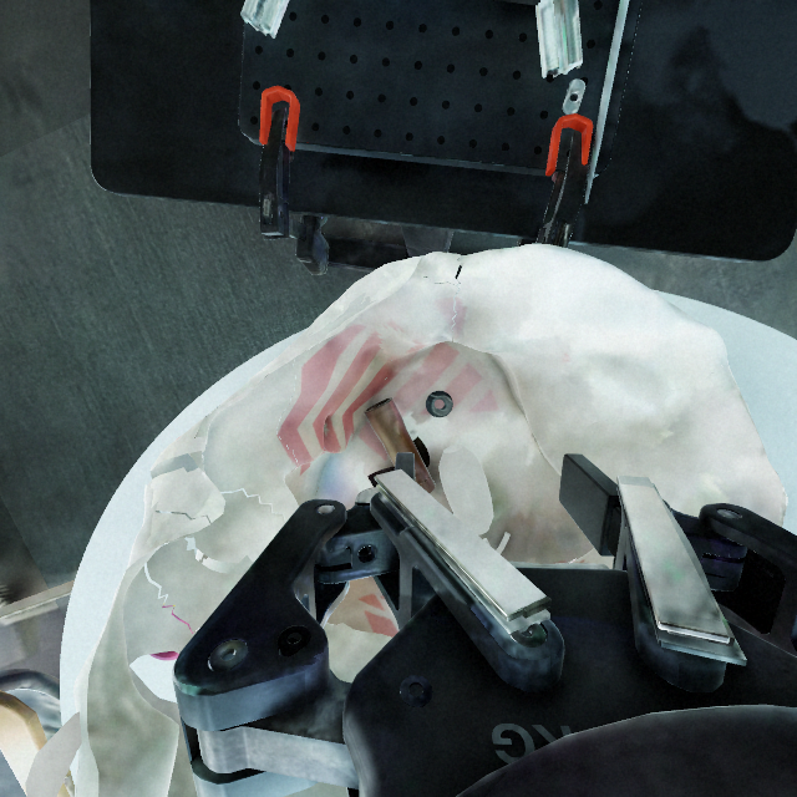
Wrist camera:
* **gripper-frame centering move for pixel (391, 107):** 48 mm to the left, then 213 mm up
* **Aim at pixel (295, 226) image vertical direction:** Up
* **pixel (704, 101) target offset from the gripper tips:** 197 mm to the right, then 220 mm up, then 206 mm forward
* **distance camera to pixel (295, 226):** 359 mm
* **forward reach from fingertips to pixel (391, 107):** 192 mm
